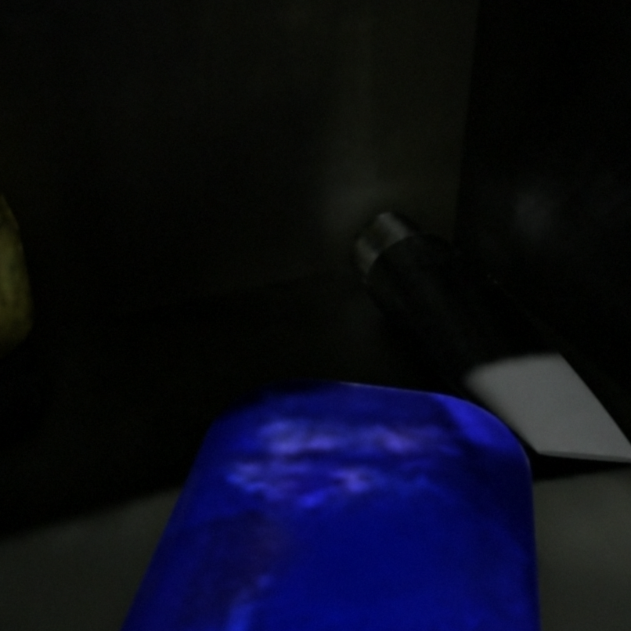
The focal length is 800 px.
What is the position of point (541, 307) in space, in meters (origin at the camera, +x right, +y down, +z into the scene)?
(0.075, -0.003, 0.263)

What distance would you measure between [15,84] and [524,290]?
0.558ft

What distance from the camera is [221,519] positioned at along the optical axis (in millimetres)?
148

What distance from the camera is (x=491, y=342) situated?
0.215m

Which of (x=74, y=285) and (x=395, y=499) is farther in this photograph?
(x=74, y=285)

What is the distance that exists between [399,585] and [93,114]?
0.523 ft

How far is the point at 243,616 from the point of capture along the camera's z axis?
13.1 centimetres

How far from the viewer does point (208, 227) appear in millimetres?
263

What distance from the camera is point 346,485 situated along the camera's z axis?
0.511 feet

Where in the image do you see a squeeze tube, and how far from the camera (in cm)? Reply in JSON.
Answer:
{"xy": [518, 394], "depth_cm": 20.0}

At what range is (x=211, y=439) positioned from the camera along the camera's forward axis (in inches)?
6.59

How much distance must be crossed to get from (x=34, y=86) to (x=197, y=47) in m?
0.047

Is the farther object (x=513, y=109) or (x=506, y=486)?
(x=513, y=109)

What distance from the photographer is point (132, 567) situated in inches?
7.10

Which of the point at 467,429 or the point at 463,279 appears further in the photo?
the point at 463,279

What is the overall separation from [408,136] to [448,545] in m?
0.167

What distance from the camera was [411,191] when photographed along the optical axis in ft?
0.944

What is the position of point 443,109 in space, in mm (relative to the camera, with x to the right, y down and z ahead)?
(44, -71, 275)
